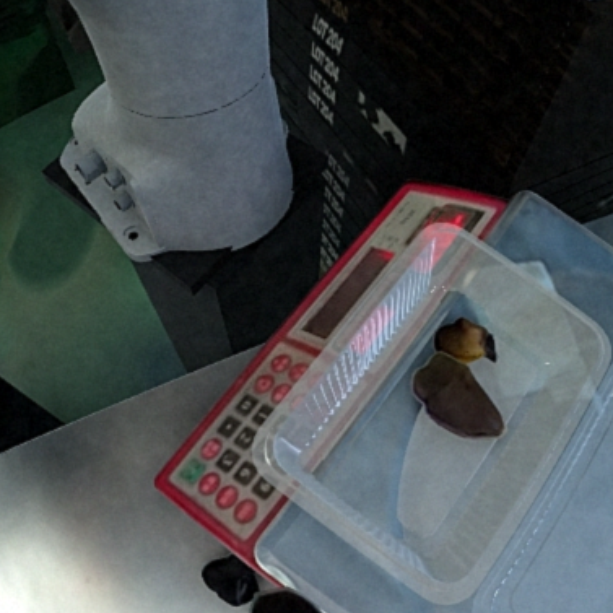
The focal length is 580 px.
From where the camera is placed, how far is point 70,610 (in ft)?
1.126

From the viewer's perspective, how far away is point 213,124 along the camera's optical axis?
35.5 cm

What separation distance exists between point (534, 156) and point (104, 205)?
0.362 m

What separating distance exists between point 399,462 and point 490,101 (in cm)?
33.3

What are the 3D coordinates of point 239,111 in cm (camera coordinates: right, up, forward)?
(-4.2, 12.6, 35.9)

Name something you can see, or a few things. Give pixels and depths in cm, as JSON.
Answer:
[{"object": "black plastic crate", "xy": [527, 34], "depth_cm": 38.8}]

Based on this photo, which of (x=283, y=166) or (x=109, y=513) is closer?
(x=109, y=513)

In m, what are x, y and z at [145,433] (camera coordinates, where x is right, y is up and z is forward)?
(-0.117, -0.090, 0.403)

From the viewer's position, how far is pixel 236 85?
338 mm

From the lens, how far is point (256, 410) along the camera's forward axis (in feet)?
1.177

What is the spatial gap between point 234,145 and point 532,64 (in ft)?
0.732

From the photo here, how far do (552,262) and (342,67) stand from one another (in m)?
0.394

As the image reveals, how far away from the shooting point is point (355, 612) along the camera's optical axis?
251 millimetres

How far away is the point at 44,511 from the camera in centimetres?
37.4

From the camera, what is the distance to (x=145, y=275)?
1.926 feet

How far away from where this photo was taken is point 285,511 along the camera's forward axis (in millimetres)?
275
